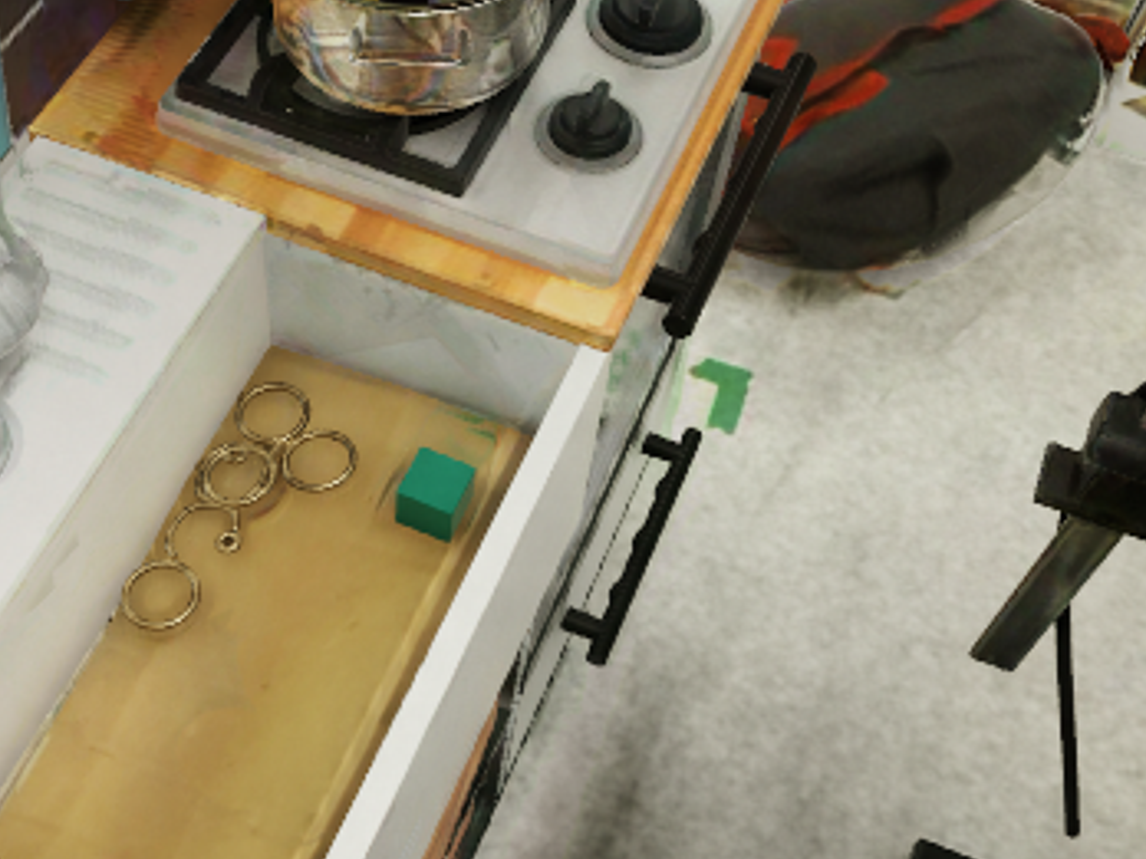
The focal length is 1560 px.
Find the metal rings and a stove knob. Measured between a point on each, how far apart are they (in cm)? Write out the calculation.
Metal rings: pixel (143, 623), depth ≈ 67.0 cm
Stove knob: pixel (640, 24), depth ≈ 70.5 cm
Offset in the image plane ≈ 34.7 cm
Depth offset = 70.5 - 67.0 = 3.5 cm
Straight-line distance = √(offset in the image plane² + depth offset²) = √(34.7² + 3.5²) = 34.9 cm
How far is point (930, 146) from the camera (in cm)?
130.9
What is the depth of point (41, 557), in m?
0.581
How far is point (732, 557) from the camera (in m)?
1.262
